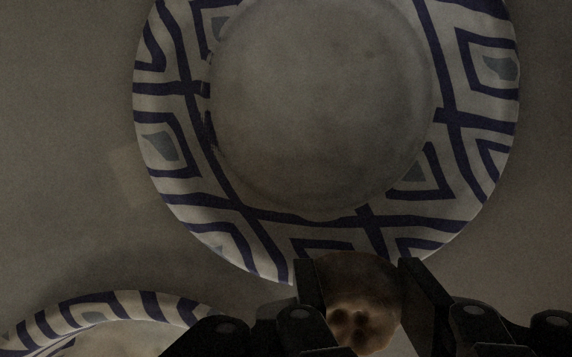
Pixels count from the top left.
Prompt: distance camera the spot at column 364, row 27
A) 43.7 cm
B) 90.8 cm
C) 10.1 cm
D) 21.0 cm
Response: D) 21.0 cm

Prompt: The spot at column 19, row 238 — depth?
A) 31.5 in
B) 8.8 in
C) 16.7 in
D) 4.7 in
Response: B) 8.8 in

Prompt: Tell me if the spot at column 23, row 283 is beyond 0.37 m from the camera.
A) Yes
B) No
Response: B) No

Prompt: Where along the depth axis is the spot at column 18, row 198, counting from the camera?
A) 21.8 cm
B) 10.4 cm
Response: A) 21.8 cm

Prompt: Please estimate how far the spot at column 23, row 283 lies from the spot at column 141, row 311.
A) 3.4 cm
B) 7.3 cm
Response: B) 7.3 cm

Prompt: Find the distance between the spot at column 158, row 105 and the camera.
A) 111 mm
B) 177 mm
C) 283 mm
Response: B) 177 mm

